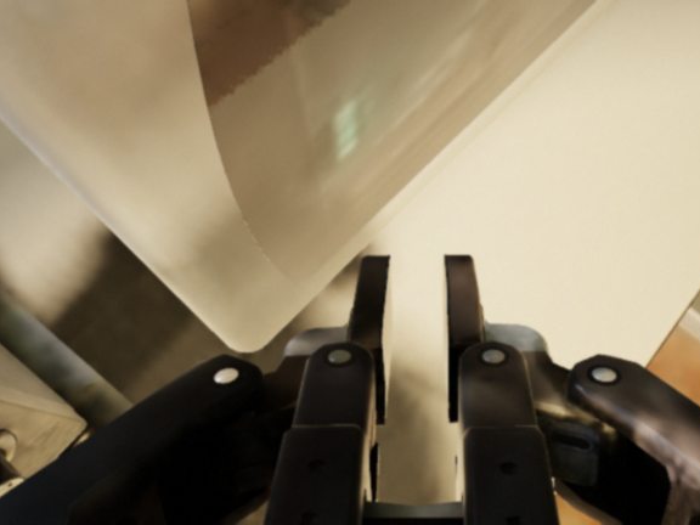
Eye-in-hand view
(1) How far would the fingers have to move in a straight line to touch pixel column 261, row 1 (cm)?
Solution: 7.8 cm
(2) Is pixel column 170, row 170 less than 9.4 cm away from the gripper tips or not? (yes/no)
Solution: yes
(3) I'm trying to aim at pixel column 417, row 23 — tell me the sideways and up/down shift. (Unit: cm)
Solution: left: 0.1 cm, then up: 4.7 cm
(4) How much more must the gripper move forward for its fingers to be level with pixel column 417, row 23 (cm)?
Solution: 9.8 cm
